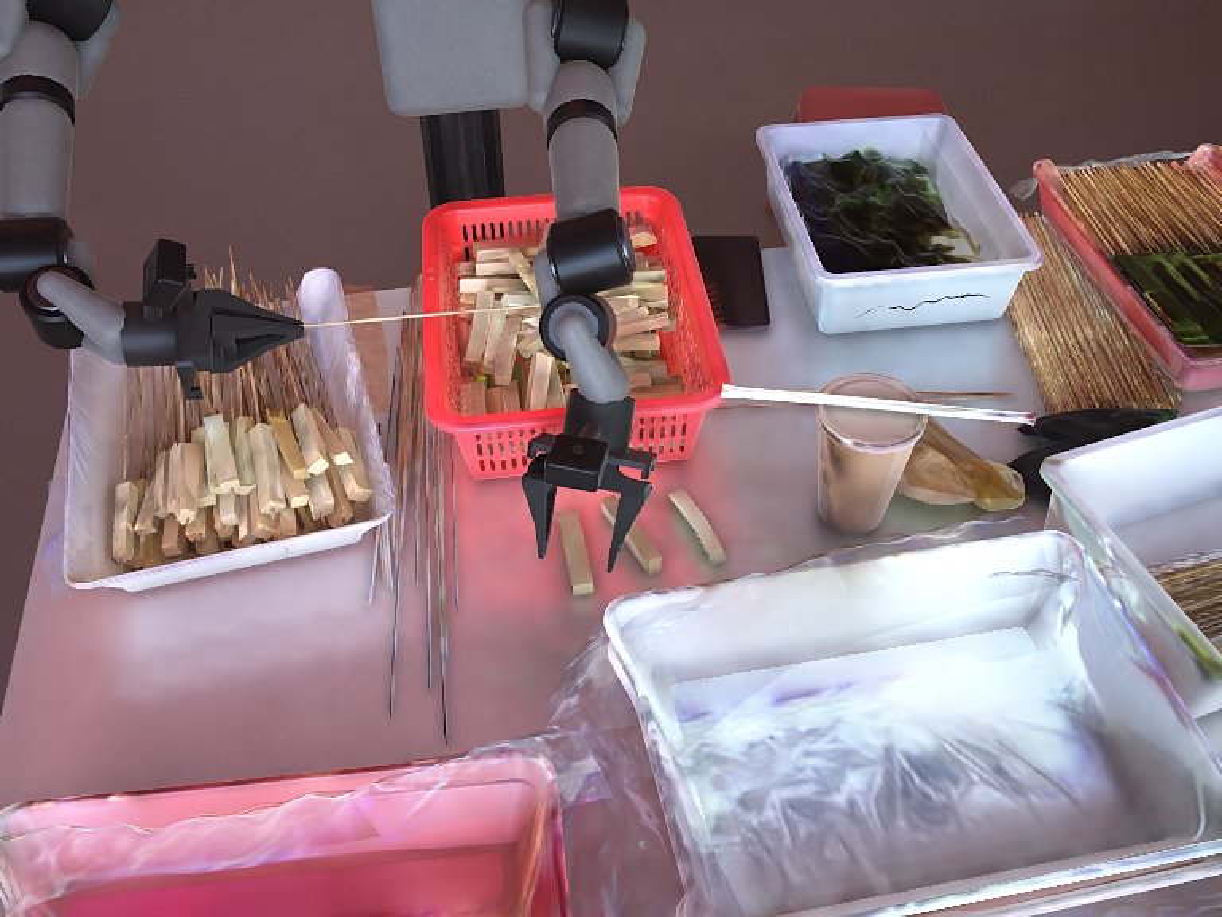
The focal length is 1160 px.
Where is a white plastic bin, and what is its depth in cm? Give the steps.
Location: (825, 296)
Edges: (781, 231), (1014, 210)
Size in the image = √((1014 − 781)² + (231 − 210)²) = 234 px
Actual size ≈ 25.3 cm
Depth = focal length × actual size ÷ size in the image = 1160 × 25.3 ÷ 234 = 125.4 cm
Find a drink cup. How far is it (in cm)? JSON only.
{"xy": [850, 492], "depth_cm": 100.3}
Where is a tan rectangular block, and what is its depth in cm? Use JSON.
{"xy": [586, 581], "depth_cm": 99.5}
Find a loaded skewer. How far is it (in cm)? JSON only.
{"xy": [260, 437], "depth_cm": 102.4}
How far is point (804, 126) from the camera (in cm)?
138.9
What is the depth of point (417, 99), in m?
1.30
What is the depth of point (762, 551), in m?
1.04
